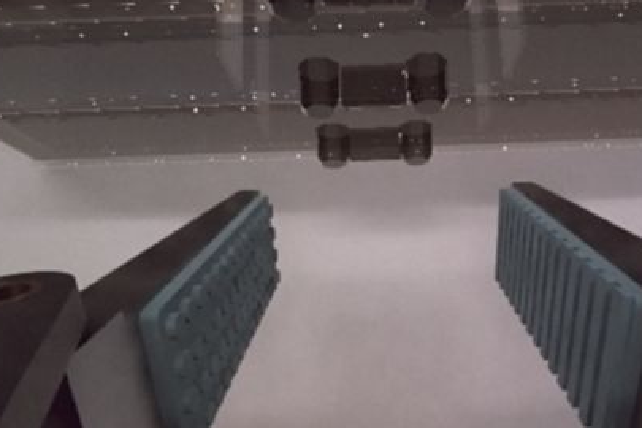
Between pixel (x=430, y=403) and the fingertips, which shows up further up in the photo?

The fingertips

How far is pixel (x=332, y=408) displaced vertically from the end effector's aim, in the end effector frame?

Down: 61 millimeters

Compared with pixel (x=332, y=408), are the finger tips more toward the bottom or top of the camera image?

Top

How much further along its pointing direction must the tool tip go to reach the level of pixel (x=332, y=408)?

17 millimeters

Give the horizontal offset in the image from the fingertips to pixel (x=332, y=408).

Left: 17 millimeters

